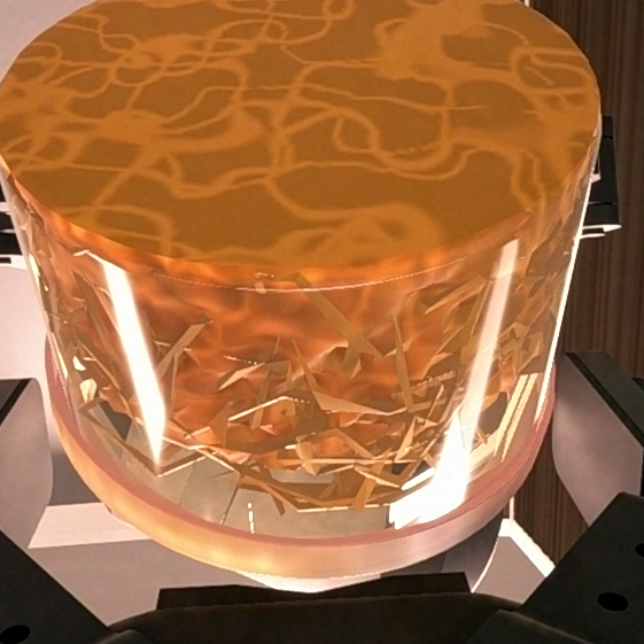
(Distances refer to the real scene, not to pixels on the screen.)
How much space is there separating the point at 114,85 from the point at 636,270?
113.1 centimetres

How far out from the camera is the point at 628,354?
1.213 m

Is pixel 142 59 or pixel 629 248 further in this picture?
pixel 629 248

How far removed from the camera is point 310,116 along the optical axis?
0.382 ft

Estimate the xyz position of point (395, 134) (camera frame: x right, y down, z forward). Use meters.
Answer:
(0.009, -0.023, 0.113)

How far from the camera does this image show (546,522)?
150.7cm

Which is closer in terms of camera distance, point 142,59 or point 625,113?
point 142,59

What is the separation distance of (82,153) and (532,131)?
0.183 ft

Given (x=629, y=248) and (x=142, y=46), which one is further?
(x=629, y=248)

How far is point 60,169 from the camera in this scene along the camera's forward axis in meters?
0.108

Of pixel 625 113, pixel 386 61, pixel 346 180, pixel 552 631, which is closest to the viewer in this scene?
pixel 552 631

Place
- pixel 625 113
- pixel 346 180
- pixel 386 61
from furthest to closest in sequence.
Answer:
pixel 625 113 > pixel 386 61 > pixel 346 180

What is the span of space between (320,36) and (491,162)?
0.127 feet

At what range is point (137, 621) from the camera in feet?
0.283

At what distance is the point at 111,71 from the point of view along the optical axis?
0.411 ft

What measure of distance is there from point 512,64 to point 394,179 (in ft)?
0.105

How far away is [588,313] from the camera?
129.5cm

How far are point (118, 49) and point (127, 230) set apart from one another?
0.139ft

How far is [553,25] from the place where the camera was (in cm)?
13.3

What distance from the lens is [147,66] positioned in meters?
0.127

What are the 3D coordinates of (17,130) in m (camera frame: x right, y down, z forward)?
(-0.039, -0.025, 0.115)

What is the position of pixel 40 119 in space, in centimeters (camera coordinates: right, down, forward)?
(-3.6, -2.6, 11.7)

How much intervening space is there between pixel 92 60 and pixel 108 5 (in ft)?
0.057
